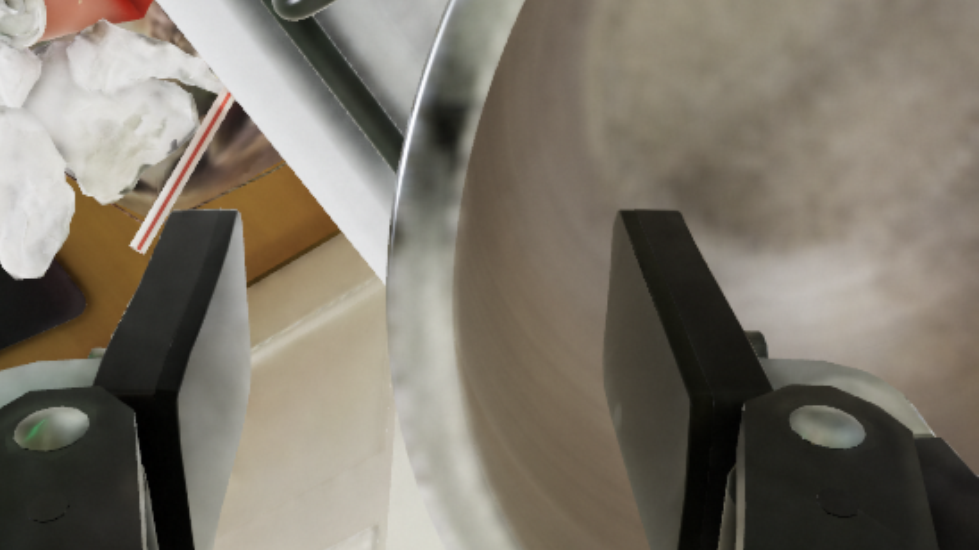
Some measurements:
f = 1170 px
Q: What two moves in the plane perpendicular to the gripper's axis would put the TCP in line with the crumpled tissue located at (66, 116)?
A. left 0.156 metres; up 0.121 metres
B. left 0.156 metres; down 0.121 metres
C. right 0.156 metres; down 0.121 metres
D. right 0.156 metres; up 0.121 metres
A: B
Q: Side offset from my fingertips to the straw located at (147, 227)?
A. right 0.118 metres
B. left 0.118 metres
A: B
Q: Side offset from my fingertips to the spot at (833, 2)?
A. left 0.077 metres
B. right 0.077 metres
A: B
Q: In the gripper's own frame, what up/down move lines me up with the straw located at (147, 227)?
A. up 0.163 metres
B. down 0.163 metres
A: B
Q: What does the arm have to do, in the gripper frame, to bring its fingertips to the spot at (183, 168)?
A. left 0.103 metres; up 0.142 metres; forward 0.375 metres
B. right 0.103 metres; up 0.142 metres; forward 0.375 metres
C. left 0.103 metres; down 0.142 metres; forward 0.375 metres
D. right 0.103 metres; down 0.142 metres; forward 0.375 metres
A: C
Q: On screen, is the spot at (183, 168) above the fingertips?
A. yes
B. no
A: A
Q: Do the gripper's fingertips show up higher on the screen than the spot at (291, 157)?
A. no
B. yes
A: A
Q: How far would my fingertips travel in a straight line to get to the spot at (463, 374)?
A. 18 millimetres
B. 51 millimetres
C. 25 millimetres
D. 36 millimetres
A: D
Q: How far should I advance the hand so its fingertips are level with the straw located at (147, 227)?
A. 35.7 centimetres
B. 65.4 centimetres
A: A
